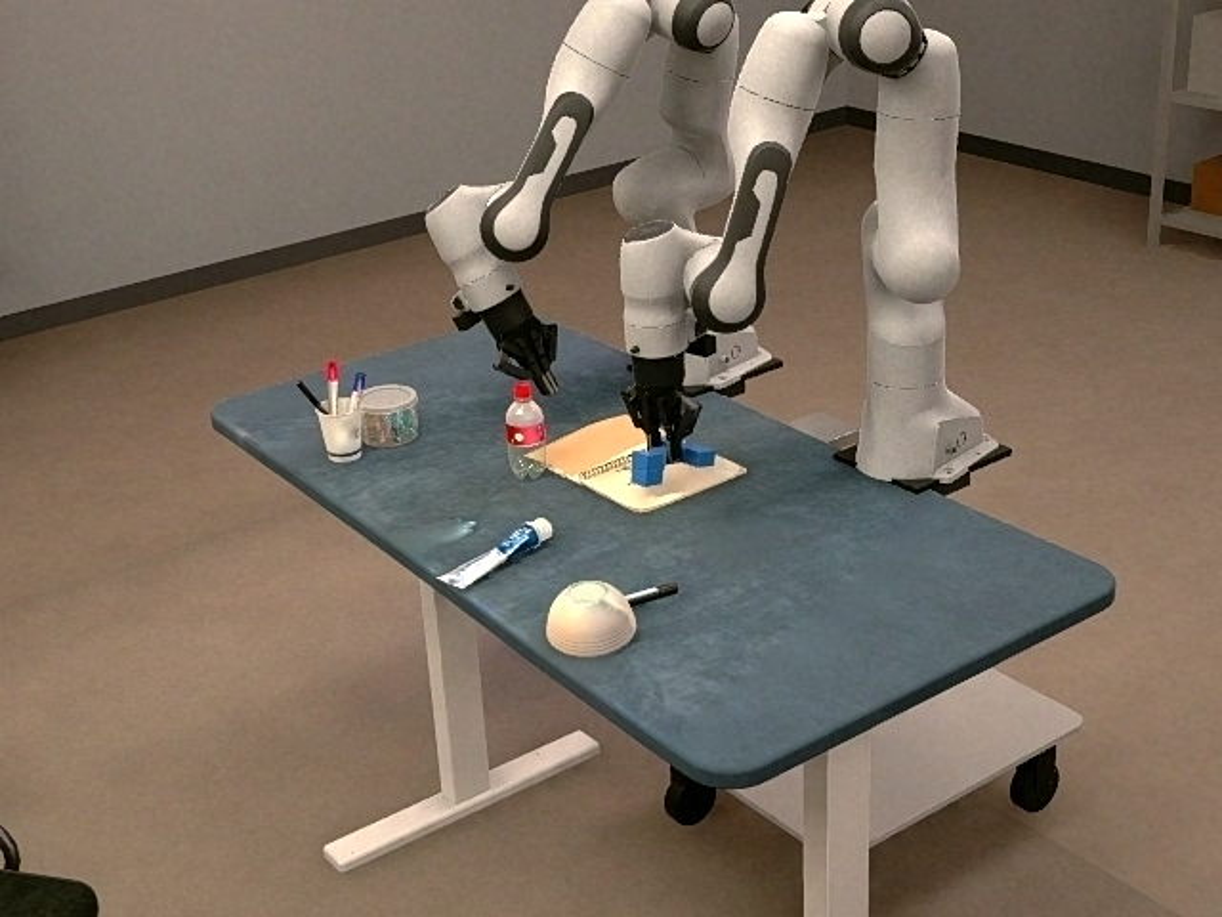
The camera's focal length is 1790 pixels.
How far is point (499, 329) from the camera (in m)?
2.72
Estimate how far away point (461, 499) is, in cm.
262.4
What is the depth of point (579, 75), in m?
2.58
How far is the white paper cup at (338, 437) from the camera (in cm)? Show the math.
Actual span ≈ 10.3 cm
Edges: (338, 397), (338, 461)
Span in pixels = 461 - 397 = 64 px
Distance from the camera = focal length · actual span / span in pixels = 1790 · 10.3 / 64 = 288.1 cm
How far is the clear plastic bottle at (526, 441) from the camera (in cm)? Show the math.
Actual span ≈ 11.9 cm
Edges: (526, 397), (526, 475)
Span in pixels = 475 - 397 = 78 px
Distance from the camera = focal length · actual span / span in pixels = 1790 · 11.9 / 78 = 273.1 cm
